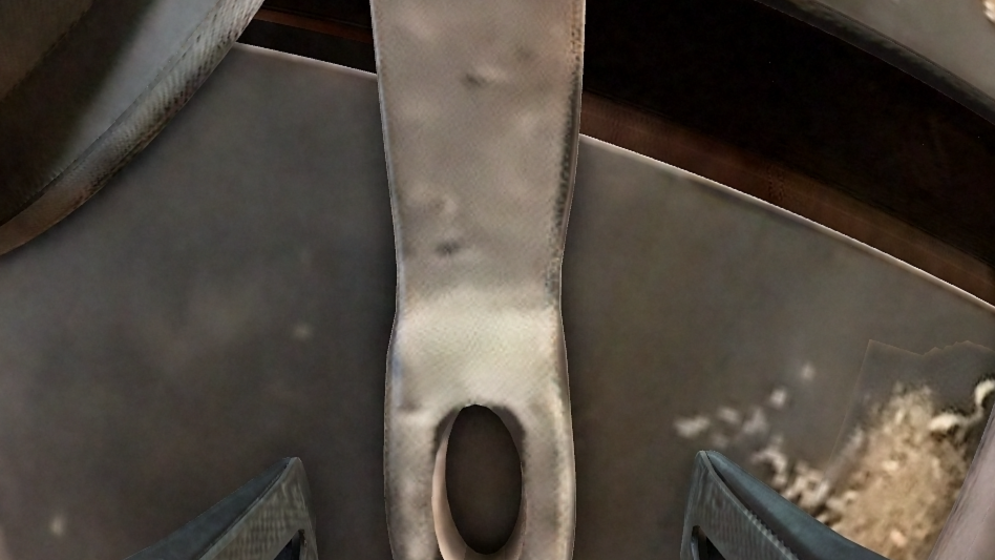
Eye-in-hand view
1. Give me the depth of the spot at (x=49, y=80). (Unit: millimeters)
93
2. What's the planar correction from the current tool axis to the spot at (x=49, y=80) (millimeters)?
left 85 and up 67
